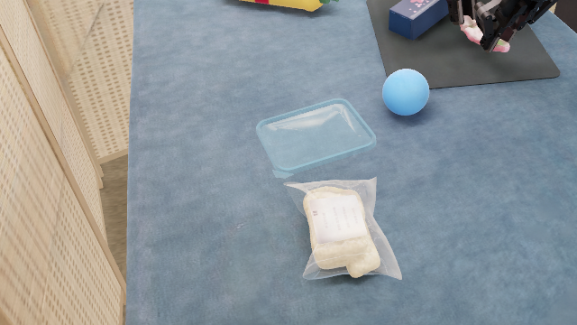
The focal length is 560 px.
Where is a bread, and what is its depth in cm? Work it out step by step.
Pixel: (353, 225)
Opposite edges: (332, 180), (352, 277)
Size in pixels = √((352 − 332)² + (277 − 180)²) = 99 px
Actual size ≈ 11.4 cm
Distance from the camera = focal length × actual size / size in pixels = 560 × 11.4 / 99 = 64.5 cm
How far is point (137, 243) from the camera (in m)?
0.655
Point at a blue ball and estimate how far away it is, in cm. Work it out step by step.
Pixel: (399, 92)
Opposite edges: (405, 68), (405, 115)
Size in pixels = 115 − 68 = 47 px
Actual size ≈ 6.2 cm
Distance from the camera = focal length × actual size / size in pixels = 560 × 6.2 / 47 = 73.9 cm
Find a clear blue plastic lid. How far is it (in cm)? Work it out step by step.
Pixel: (338, 139)
Opposite edges: (265, 151), (363, 119)
Size in pixels = √((363 − 265)² + (151 − 119)²) = 103 px
Actual size ≈ 14.3 cm
Distance from the camera = focal length × actual size / size in pixels = 560 × 14.3 / 103 = 77.7 cm
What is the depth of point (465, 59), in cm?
86.7
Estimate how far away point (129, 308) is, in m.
0.591
